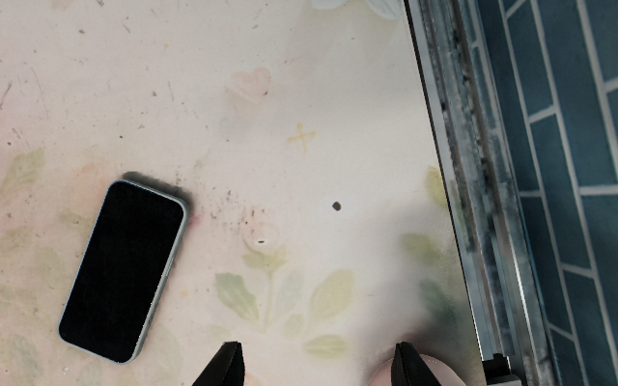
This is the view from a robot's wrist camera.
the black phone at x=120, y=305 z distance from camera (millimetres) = 291
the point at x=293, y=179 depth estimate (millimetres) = 301
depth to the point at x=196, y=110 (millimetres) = 306
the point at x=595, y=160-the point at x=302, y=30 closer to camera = point at x=595, y=160
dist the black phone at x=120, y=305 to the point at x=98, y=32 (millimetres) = 245
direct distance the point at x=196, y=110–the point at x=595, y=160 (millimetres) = 305
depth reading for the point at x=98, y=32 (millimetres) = 312
